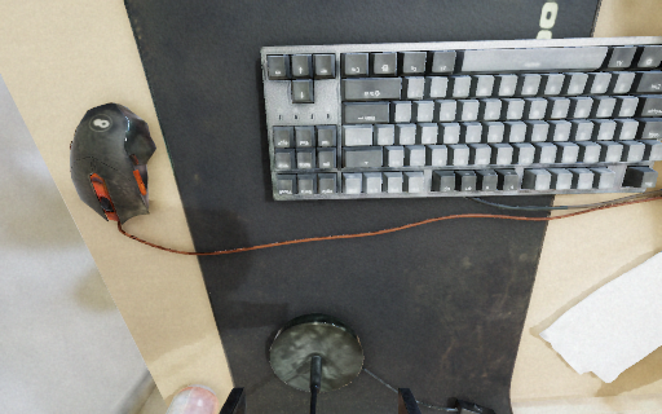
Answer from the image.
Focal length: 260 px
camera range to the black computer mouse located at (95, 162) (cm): 23
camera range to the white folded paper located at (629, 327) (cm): 33
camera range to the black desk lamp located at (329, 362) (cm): 33
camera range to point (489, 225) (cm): 29
